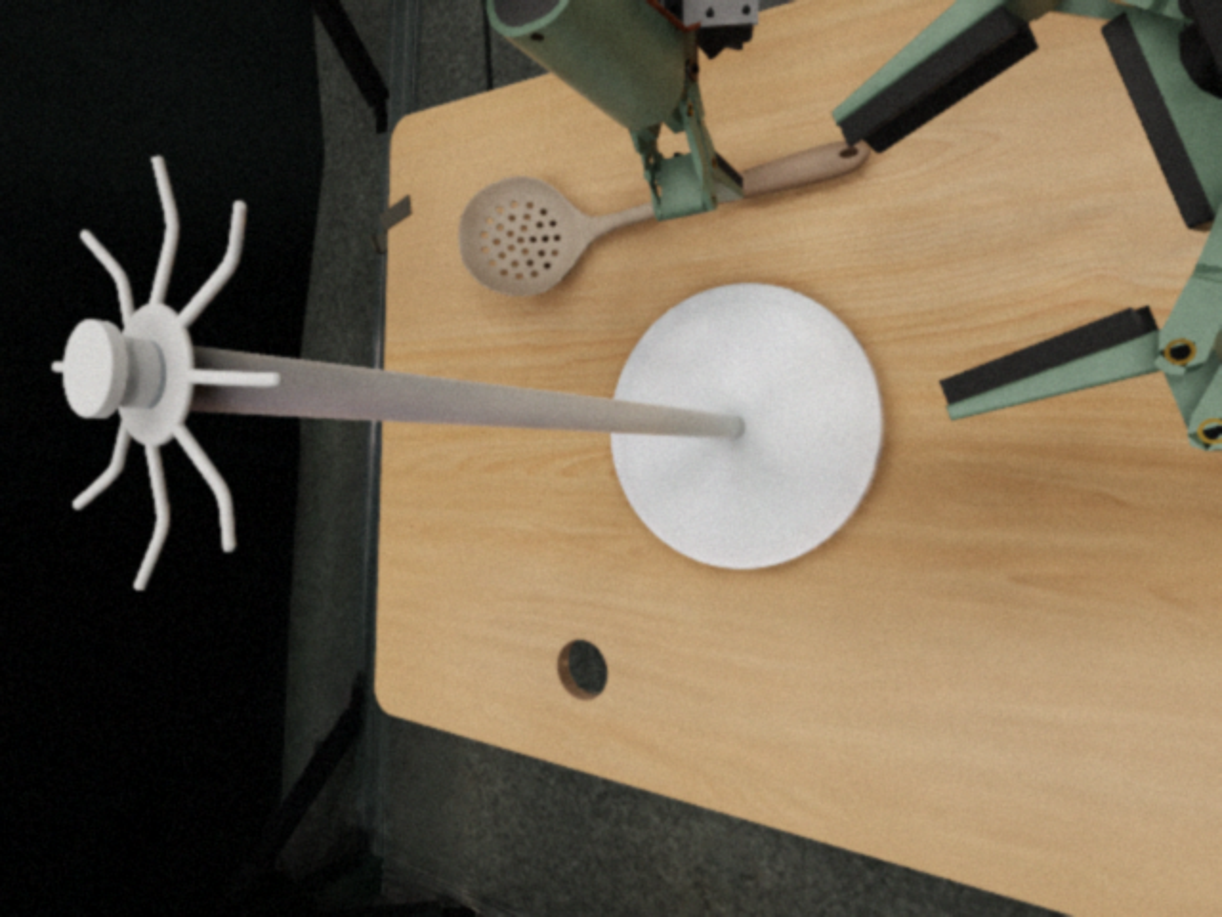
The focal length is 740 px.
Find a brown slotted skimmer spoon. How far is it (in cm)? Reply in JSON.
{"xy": [577, 228], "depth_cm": 61.7}
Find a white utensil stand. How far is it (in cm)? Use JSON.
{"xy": [722, 423], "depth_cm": 50.2}
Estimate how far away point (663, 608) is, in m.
0.580
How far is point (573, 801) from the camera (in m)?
1.351
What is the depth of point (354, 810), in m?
1.653
